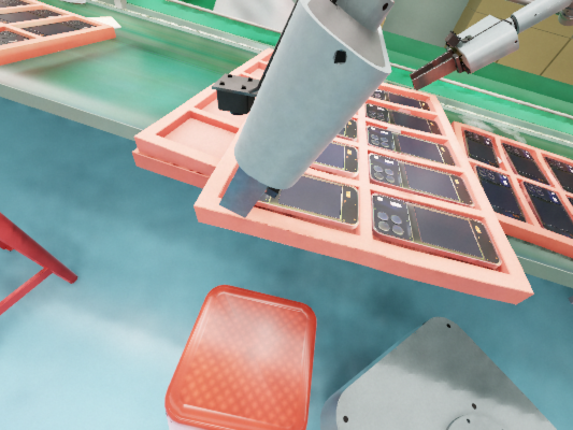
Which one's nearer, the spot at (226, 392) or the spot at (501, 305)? The spot at (226, 392).
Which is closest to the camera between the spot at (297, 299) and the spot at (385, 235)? The spot at (385, 235).
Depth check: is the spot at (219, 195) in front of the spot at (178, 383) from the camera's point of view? Yes.
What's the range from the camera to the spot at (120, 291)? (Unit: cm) 102.8 cm.
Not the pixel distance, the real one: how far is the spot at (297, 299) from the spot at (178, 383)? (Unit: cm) 68.1 cm.
